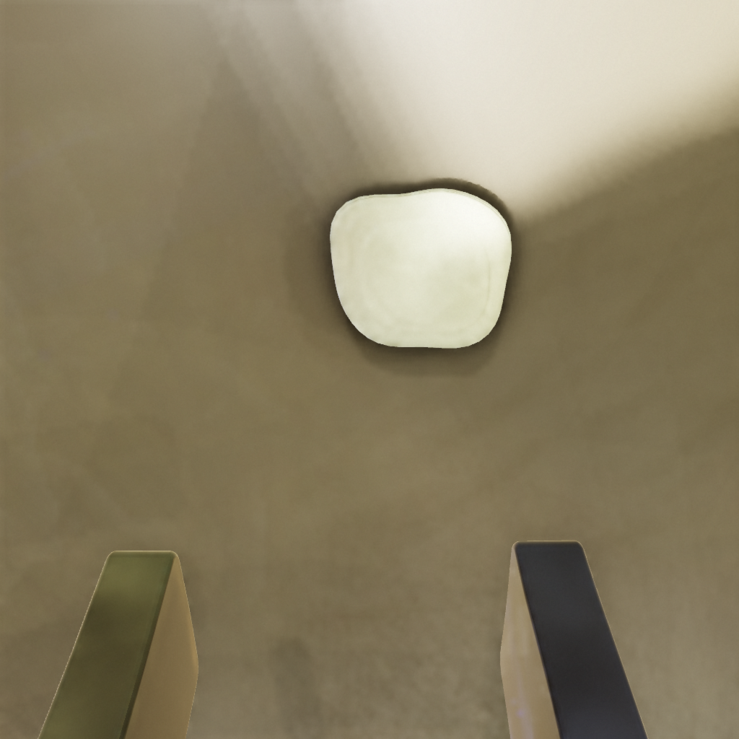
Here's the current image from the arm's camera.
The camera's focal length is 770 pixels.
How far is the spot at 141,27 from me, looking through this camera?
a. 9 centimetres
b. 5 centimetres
a
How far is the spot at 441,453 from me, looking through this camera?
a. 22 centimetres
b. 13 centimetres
b
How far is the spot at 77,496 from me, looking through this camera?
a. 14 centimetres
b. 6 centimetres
a
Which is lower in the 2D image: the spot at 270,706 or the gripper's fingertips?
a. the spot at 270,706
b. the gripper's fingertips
a
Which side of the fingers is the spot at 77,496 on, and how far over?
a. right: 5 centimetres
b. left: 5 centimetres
b
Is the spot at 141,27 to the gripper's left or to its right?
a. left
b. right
a
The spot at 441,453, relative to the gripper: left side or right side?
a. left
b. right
b
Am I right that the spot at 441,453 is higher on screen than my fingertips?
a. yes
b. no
a
